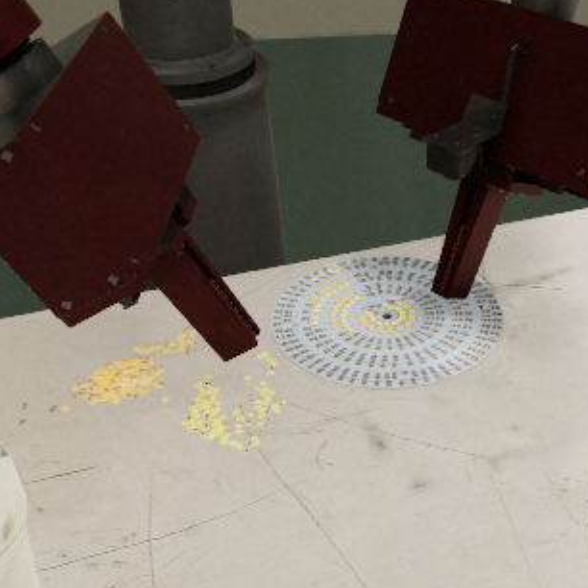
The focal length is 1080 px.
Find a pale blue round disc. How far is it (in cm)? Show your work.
Position in the image: (410, 343)
Edge pixels: (270, 322), (503, 322)
Span in the image = 503 − 270 = 233 px
True span ≈ 13.9 cm
Depth = focal length × true span / span in the image = 1080 × 13.9 / 233 = 64.4 cm
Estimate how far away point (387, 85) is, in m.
0.66
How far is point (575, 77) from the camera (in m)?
0.58
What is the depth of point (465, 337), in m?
0.63
